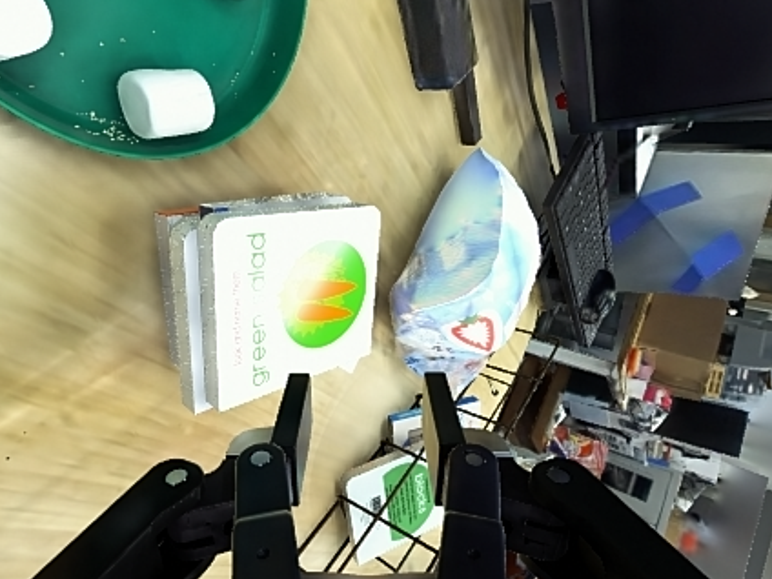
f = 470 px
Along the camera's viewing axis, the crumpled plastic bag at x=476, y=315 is three hundred fifty-four millimetres out.
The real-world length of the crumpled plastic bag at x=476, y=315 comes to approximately one hundred eighty-nine millimetres.
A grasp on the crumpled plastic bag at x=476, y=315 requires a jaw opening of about one hundred ten millimetres.
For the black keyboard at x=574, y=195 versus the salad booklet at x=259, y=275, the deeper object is the black keyboard.
